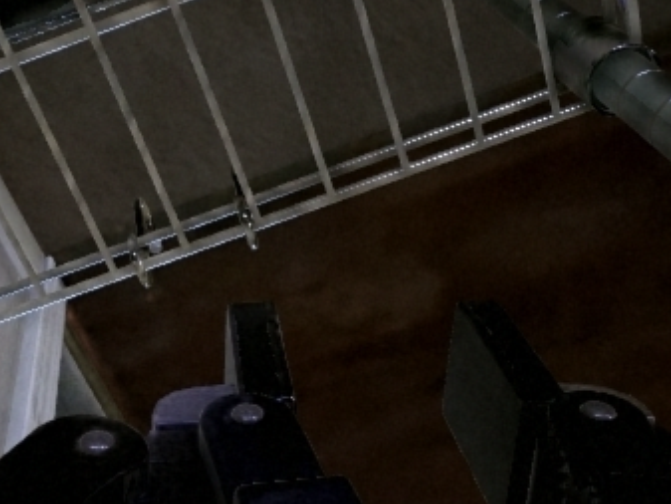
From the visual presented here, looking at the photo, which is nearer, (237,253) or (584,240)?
(237,253)

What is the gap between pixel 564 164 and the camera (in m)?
1.082

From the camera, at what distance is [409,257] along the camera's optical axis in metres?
1.102

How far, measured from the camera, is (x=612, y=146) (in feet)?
3.550

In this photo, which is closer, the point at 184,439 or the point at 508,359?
the point at 184,439

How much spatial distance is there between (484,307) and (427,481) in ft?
3.747

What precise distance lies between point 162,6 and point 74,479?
26.3cm

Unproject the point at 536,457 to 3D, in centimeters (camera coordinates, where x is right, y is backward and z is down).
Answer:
(2.6, -13.0, 2.6)

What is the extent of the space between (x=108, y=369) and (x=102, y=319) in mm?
67

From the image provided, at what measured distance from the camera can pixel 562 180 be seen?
1.091m

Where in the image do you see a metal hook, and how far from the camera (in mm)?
(138, 200), 431 mm

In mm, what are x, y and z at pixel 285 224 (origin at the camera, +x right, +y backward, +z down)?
(-53, -1054, -29)

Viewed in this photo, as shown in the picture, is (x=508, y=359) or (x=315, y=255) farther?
(x=315, y=255)

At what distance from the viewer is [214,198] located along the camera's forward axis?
1017mm

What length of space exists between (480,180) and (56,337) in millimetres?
470

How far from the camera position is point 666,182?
1.115m

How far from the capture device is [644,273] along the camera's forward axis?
1.169 m

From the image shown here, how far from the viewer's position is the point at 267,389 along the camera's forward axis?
13.2 centimetres
